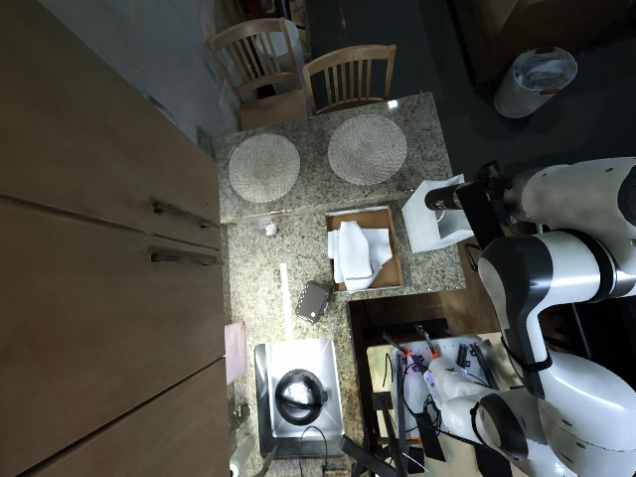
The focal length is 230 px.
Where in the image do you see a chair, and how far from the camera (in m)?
[376,52], 1.137 m

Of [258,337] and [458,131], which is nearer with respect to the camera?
[258,337]

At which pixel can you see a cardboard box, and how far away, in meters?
(394, 275), 1.122 meters

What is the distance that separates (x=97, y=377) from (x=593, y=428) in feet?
2.22

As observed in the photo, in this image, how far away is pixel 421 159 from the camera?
1.09m

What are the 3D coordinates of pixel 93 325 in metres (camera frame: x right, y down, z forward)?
(-0.299, 0.116, 0.306)

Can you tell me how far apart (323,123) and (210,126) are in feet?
2.14

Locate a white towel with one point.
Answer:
(358, 242)

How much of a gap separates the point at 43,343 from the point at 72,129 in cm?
27.3

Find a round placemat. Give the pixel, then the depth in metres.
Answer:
[251,178], 1.191 metres

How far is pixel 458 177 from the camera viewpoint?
2.836ft

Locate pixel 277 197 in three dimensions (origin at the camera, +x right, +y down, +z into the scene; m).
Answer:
(-0.202, -0.207, 1.152)

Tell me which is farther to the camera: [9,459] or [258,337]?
[258,337]

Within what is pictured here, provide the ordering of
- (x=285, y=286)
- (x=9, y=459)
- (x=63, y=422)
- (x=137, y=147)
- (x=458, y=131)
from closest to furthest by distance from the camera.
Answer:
(x=9, y=459) → (x=63, y=422) → (x=137, y=147) → (x=285, y=286) → (x=458, y=131)

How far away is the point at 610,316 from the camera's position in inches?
49.77

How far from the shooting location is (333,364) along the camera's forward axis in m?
1.23

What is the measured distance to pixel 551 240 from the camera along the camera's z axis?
29.2 centimetres

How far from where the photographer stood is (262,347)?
4.165 ft

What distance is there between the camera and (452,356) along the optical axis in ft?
3.60

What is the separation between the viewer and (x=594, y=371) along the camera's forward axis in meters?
0.34

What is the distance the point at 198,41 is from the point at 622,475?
82.02 inches
